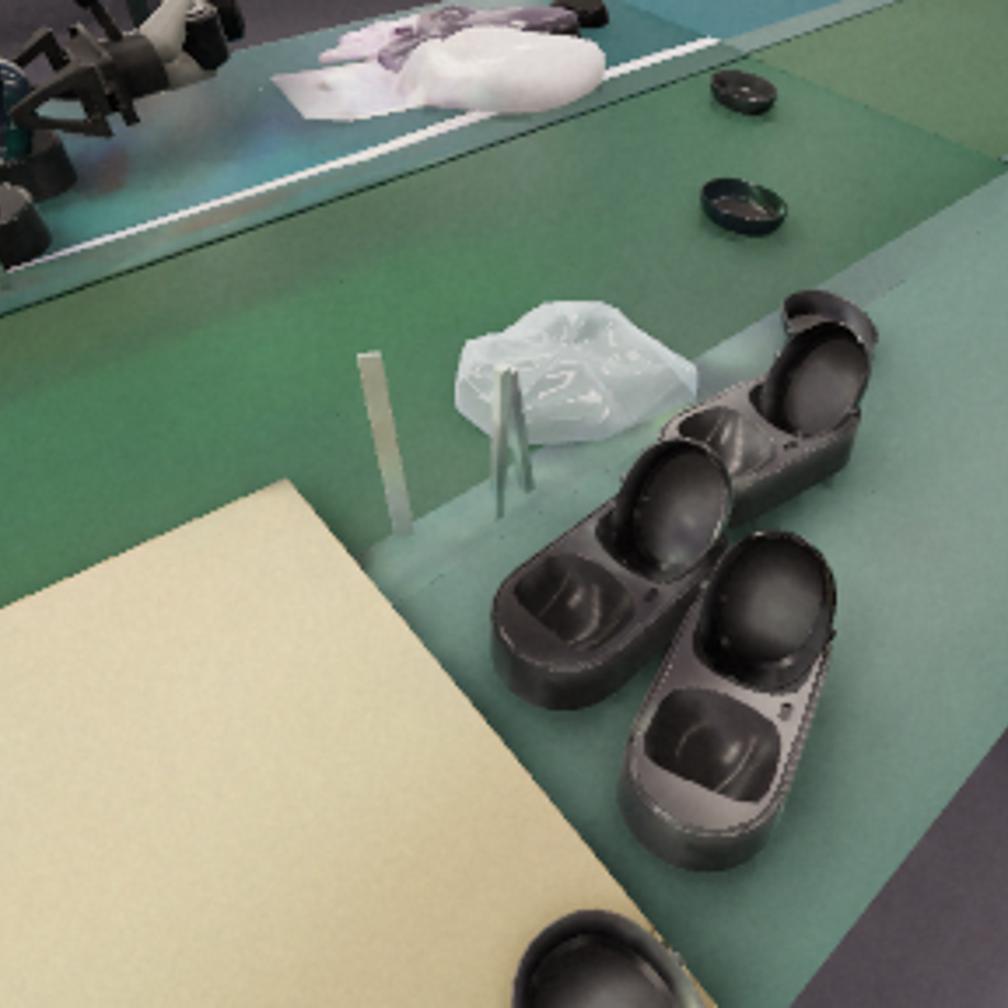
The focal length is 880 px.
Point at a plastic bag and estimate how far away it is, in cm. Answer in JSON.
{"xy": [572, 400], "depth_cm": 67.7}
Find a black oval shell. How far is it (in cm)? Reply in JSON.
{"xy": [726, 197], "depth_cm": 96.6}
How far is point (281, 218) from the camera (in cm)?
88.1
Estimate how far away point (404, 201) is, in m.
0.923
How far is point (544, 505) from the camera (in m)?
0.637
